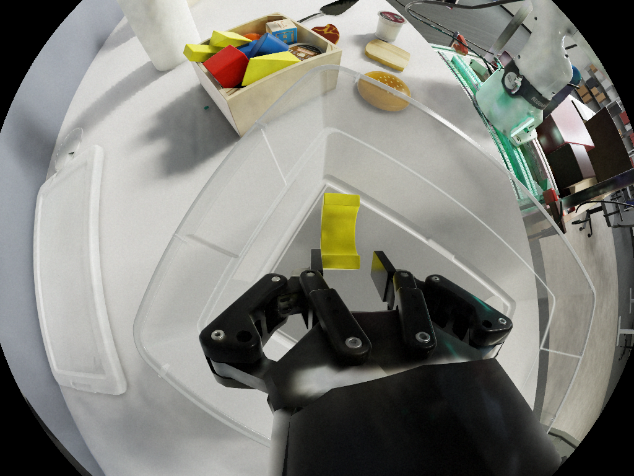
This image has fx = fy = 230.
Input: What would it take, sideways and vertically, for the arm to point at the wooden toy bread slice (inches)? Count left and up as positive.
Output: (-3.2, +9.4)
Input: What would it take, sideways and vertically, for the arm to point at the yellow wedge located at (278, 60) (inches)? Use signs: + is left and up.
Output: (+2.2, +6.7)
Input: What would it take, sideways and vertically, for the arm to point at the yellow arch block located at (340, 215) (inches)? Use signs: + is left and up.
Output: (+0.1, +1.1)
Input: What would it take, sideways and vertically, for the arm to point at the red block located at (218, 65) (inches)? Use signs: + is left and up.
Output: (+4.3, +6.6)
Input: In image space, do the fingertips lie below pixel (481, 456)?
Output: no
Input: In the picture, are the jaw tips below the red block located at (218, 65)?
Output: yes
